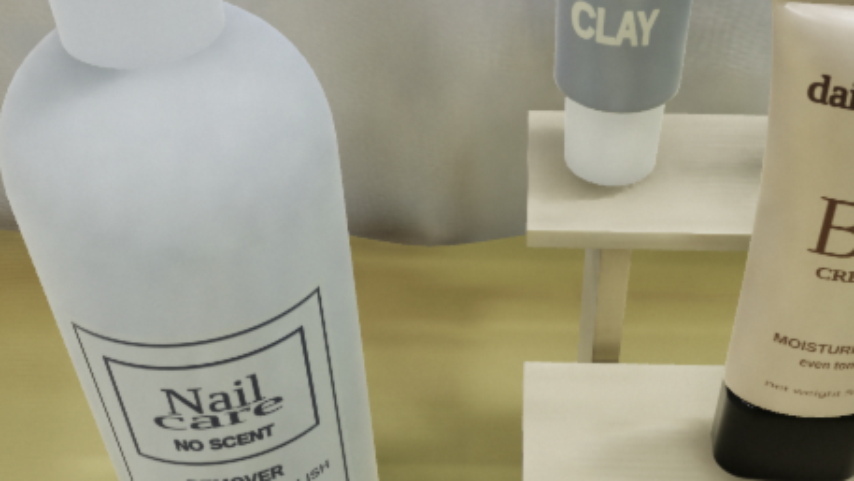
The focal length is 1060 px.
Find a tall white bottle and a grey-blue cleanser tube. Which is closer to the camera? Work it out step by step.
Tall white bottle: pixel (189, 206), depth: about 18.3 cm
Grey-blue cleanser tube: pixel (612, 45), depth: about 22.6 cm
Depths: 18.3 < 22.6
Closer to the camera: tall white bottle
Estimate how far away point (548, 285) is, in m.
0.405
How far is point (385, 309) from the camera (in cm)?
39.3
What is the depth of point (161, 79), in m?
0.181
